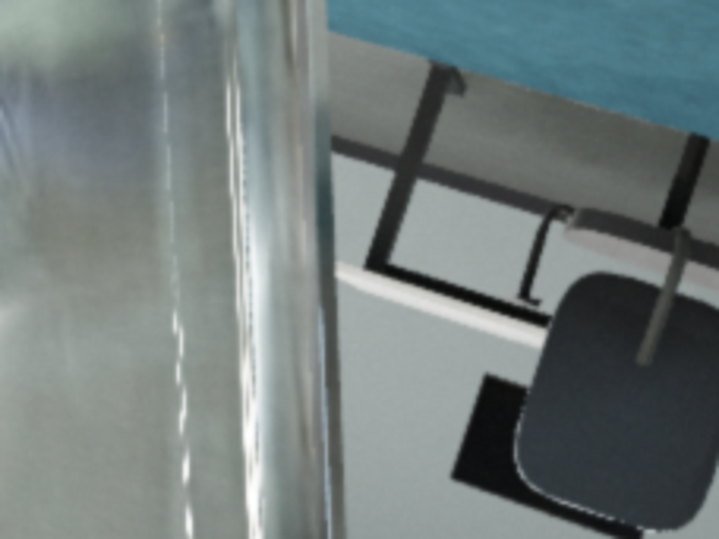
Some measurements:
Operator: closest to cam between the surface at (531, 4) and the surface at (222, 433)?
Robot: surface at (222, 433)
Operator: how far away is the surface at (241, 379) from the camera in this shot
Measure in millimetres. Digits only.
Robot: 169
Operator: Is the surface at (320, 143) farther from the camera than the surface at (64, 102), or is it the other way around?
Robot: surface at (64, 102)
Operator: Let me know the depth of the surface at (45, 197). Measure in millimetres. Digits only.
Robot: 210
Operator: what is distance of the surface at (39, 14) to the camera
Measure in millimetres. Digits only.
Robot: 203
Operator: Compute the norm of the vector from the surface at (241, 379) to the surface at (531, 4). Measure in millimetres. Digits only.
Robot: 612
